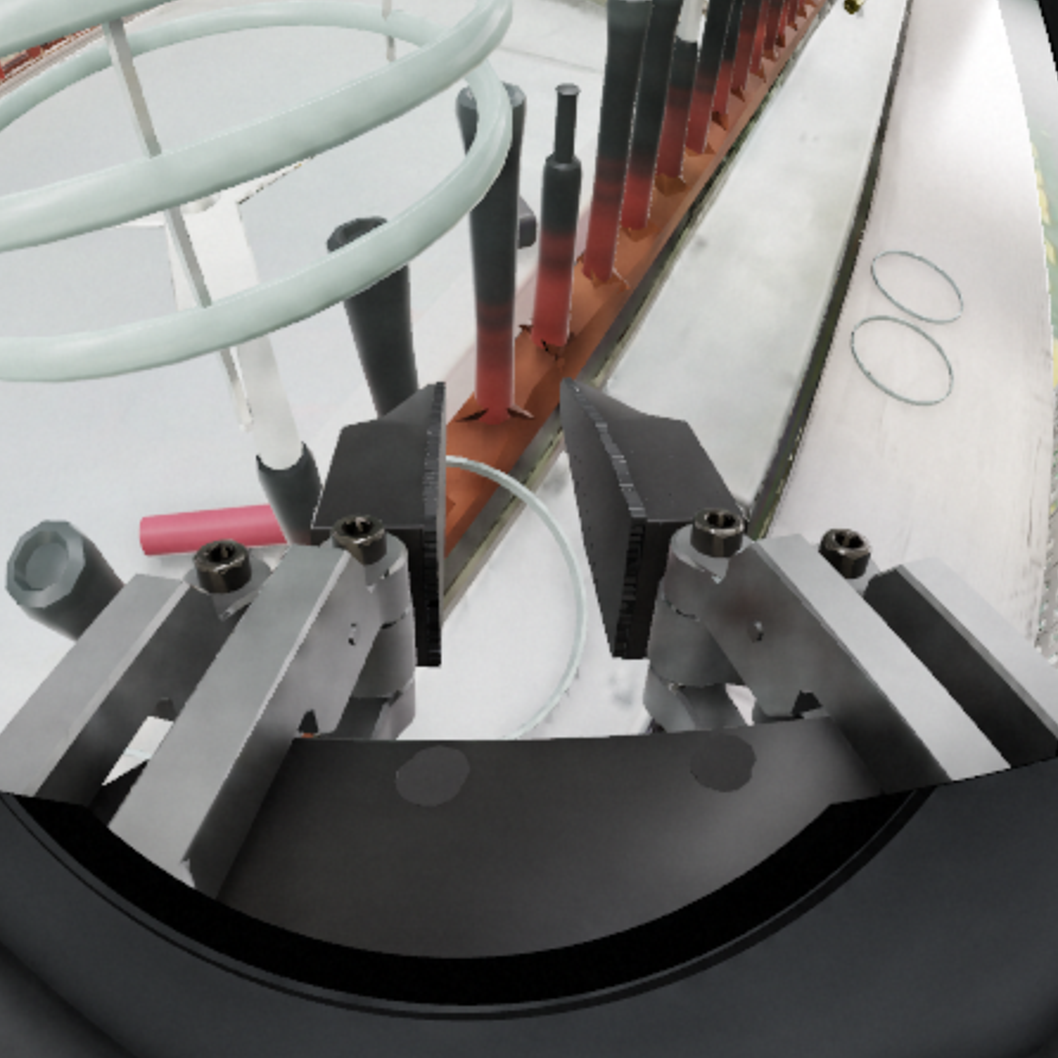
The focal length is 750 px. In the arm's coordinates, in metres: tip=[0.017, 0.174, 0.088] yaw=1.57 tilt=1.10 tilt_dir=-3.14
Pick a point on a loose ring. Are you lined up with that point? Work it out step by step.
Loose ring: at (558, 693)
Spot straight below the gripper: (488, 690)
Offset right in the picture ≈ 0.025 m
Offset up in the picture ≈ -0.004 m
Picture right, in the arm's axes = (cos(yaw), sin(yaw)) = (cos(1.57), sin(1.57)) = (0.001, 1.000)
Picture up, in the arm's axes = (-sin(yaw), cos(yaw)) = (-1.000, 0.001)
Move = offset right × picture right + offset up × picture up = 0.025 × (0.001, 1.000) + (-0.004) × (-1.000, 0.001) = (0.004, 0.025) m
New position = tip + move = (0.017, 0.174) + (0.004, 0.025) = (0.021, 0.199) m
Length of the move = √(0.004² + 0.025²) = 0.025 m
Lined up (within 0.02 m)? 0.025 ≥ 0.02, so no
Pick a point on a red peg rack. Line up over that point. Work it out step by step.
Red peg rack: at (639, 174)
Spot straight below the gripper: (488, 690)
Offset right in the picture ≈ 0.083 m
Offset up in the picture ≈ 0.233 m
Picture right, in the arm's axes = (cos(yaw), sin(yaw)) = (cos(1.57), sin(1.57)) = (0.001, 1.000)
Picture up, in the arm's axes = (-sin(yaw), cos(yaw)) = (-1.000, 0.001)
Move = offset right × picture right + offset up × picture up = 0.083 × (0.001, 1.000) + 0.233 × (-1.000, 0.001) = (-0.233, 0.083) m
New position = tip + move = (0.017, 0.174) + (-0.233, 0.083) = (-0.216, 0.257) m
Length of the move = √((-0.233)² + 0.083²) = 0.247 m
Lined up to begin with (within 0.02 m)? 0.247 ≥ 0.02, so no
